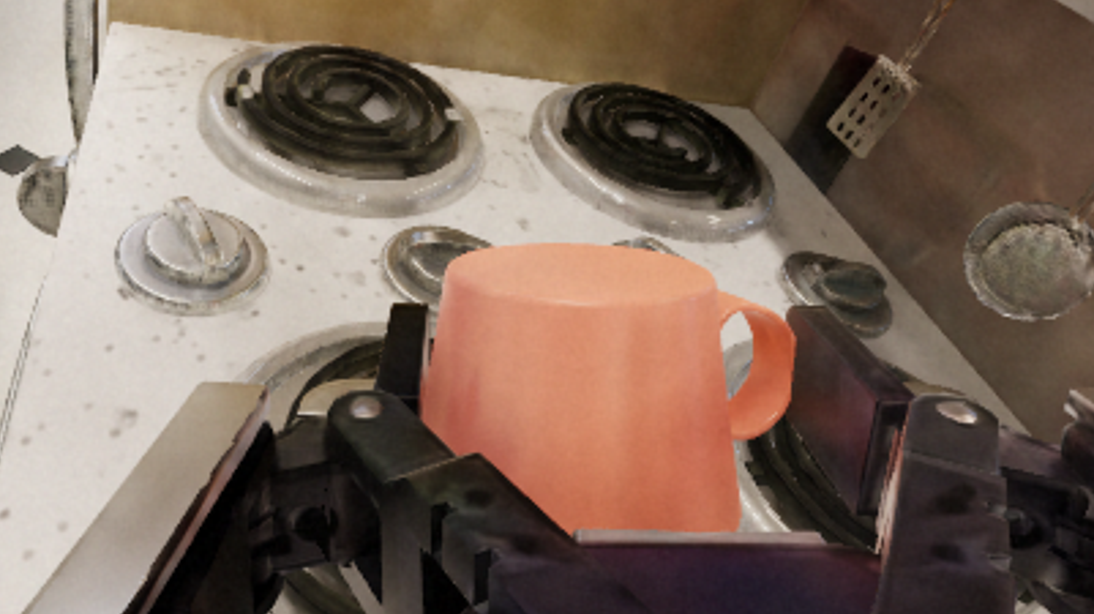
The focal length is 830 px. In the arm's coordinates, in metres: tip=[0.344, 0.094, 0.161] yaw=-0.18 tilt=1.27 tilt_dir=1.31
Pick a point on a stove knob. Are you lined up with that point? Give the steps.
Stove knob: at (195, 255)
Spot straight below the gripper: (489, 543)
Offset right in the picture ≈ -0.101 m
Offset up in the picture ≈ 0.096 m
Picture right, in the arm's axes = (cos(yaw), sin(yaw)) = (cos(-0.18), sin(-0.18)) = (0.984, -0.179)
Picture up, in the arm's axes = (-sin(yaw), cos(yaw)) = (0.179, 0.984)
Move = offset right × picture right + offset up × picture up = -0.101 × (0.984, -0.179) + 0.096 × (0.179, 0.984) = (-0.082, 0.113) m
Target = tip + move = (0.344, 0.094) + (-0.082, 0.113) = (0.262, 0.207) m
Distance to move = √((-0.082)² + 0.113²) = 0.140 m
Lined up (within 0.02 m)? 0.140 ≥ 0.02, so no
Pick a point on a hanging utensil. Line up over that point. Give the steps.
Hanging utensil: at (1054, 257)
Spot straight below the gripper: (489, 543)
Offset right in the picture ≈ 0.189 m
Offset up in the picture ≈ 0.101 m
Picture right, in the arm's axes = (cos(yaw), sin(yaw)) = (cos(-0.18), sin(-0.18)) = (0.984, -0.179)
Picture up, in the arm's axes = (-sin(yaw), cos(yaw)) = (0.179, 0.984)
Move = offset right × picture right + offset up × picture up = 0.189 × (0.984, -0.179) + 0.101 × (0.179, 0.984) = (0.204, 0.066) m
Target = tip + move = (0.344, 0.094) + (0.204, 0.066) = (0.548, 0.160) m
Distance to move = √(0.204² + 0.066²) = 0.214 m
Already lined up (within 0.02 m)? 0.214 ≥ 0.02, so no
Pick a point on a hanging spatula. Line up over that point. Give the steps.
Hanging spatula: at (890, 75)
Spot straight below the gripper: (489, 543)
Offset right in the picture ≈ 0.162 m
Offset up in the picture ≈ 0.202 m
Picture right, in the arm's axes = (cos(yaw), sin(yaw)) = (cos(-0.18), sin(-0.18)) = (0.984, -0.179)
Picture up, in the arm's axes = (-sin(yaw), cos(yaw)) = (0.179, 0.984)
Move = offset right × picture right + offset up × picture up = 0.162 × (0.984, -0.179) + 0.202 × (0.179, 0.984) = (0.196, 0.170) m
Target = tip + move = (0.344, 0.094) + (0.196, 0.170) = (0.540, 0.264) m
Distance to move = √(0.196² + 0.170²) = 0.259 m
Already lined up (within 0.02 m)? 0.259 ≥ 0.02, so no
